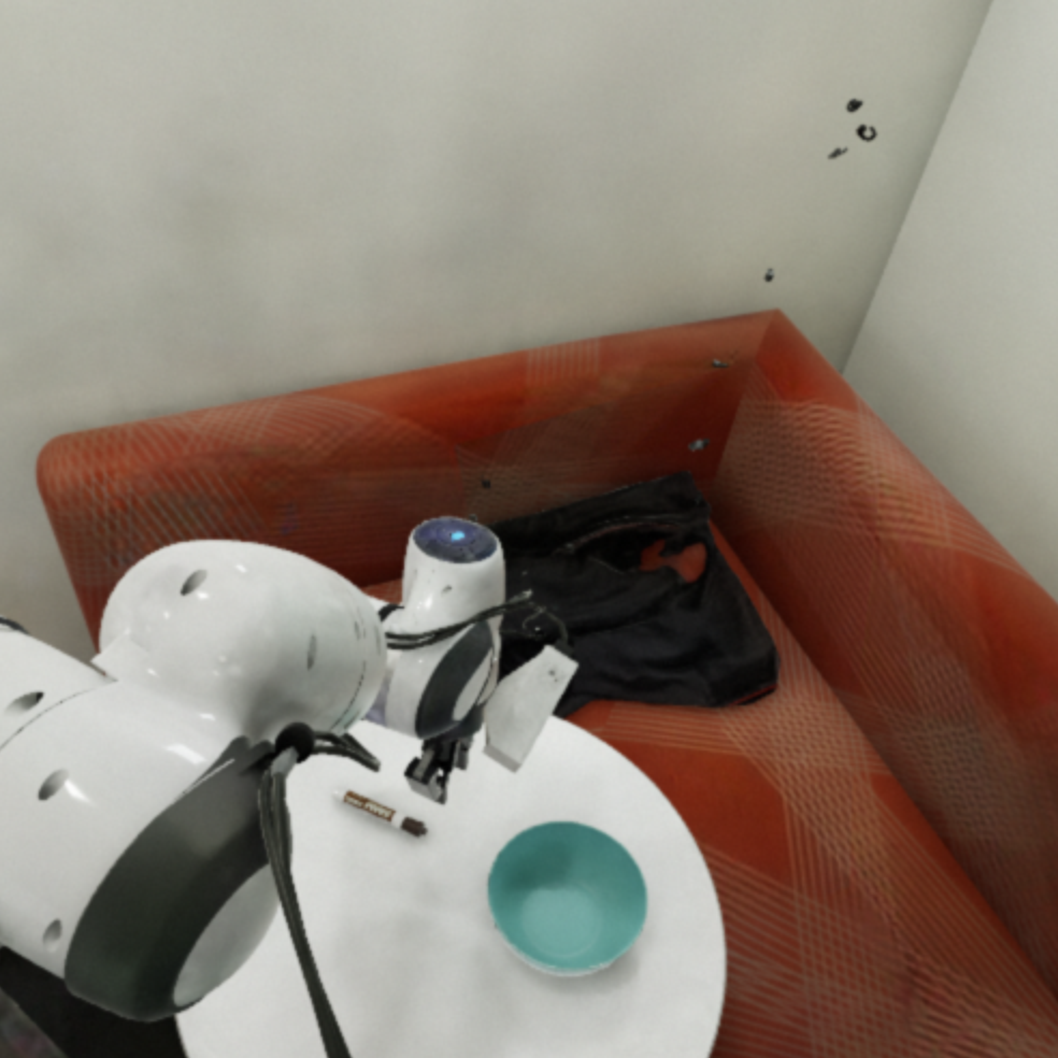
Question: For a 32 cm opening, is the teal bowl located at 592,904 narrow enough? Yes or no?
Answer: yes

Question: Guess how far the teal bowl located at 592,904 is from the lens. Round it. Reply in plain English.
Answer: 109 cm or so.

